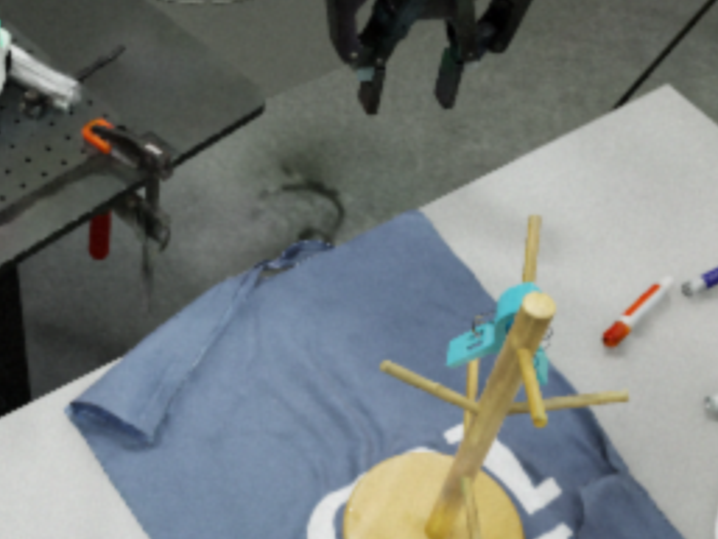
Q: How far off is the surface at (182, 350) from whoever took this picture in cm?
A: 111.9
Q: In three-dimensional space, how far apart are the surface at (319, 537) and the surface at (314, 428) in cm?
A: 11.2
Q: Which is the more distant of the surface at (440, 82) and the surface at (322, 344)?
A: surface at (322, 344)
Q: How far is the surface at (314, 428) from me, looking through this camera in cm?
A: 109.7
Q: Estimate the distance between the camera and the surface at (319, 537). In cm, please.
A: 102.7
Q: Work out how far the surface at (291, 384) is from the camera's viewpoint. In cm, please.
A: 112.8
